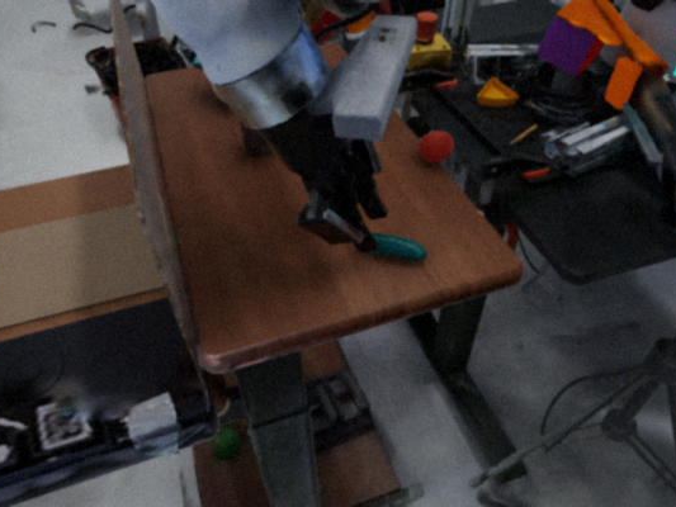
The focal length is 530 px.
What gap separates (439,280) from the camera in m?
0.547

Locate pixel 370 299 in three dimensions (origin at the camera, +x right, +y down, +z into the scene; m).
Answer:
(0.033, 0.046, 0.530)

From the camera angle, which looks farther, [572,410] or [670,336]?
[670,336]

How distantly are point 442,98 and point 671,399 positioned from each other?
0.622 m

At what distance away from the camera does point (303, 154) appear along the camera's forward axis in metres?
0.446

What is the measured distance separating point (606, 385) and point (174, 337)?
1.122m

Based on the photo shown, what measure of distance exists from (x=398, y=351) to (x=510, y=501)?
0.425 meters

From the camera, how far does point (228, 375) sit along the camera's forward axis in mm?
1258

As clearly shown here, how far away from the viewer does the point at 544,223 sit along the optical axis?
0.675 meters

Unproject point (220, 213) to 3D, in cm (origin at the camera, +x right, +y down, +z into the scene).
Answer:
(-14.1, -4.8, 62.5)

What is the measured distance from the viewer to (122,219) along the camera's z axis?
80.2 cm

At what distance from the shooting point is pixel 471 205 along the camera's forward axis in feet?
2.064

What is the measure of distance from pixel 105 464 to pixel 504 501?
34.88 inches

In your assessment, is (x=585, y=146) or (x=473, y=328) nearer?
(x=585, y=146)

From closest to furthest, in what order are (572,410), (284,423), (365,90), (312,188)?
(365,90), (312,188), (284,423), (572,410)

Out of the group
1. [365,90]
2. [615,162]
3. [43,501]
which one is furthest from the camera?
[43,501]

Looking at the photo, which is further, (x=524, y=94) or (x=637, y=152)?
(x=524, y=94)

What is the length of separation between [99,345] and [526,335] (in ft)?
3.709

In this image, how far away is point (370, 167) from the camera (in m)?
0.545

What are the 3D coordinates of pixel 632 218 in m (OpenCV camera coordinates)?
(0.376, -0.045, 0.681)

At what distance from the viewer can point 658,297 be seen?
4.903ft

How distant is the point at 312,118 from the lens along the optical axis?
428 millimetres

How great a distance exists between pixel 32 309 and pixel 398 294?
0.484 meters
